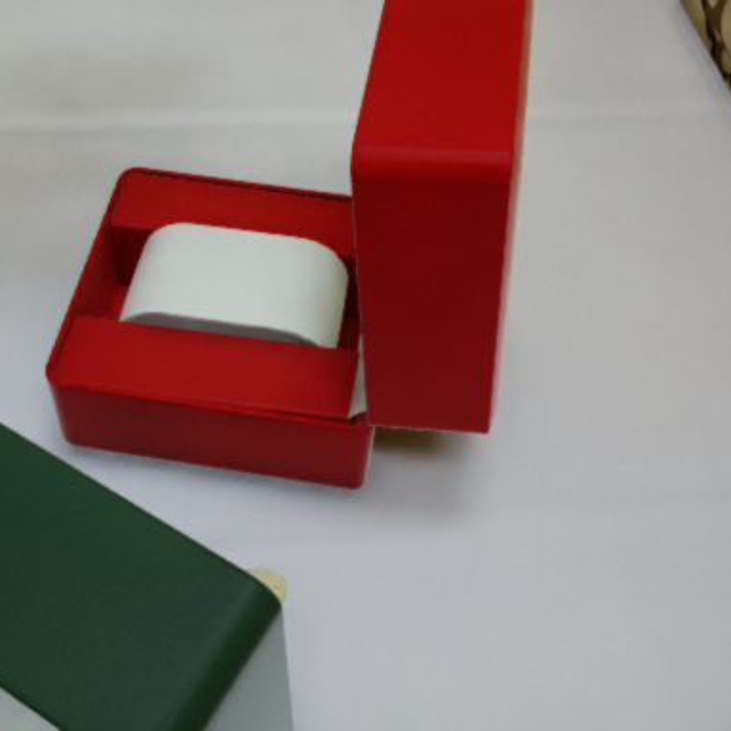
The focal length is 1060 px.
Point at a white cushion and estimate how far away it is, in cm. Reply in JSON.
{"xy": [252, 267], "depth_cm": 35.9}
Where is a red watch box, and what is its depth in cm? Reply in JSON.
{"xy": [440, 364], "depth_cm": 29.3}
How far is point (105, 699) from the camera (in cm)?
16.4
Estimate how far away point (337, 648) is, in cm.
32.5
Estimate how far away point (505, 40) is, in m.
0.26
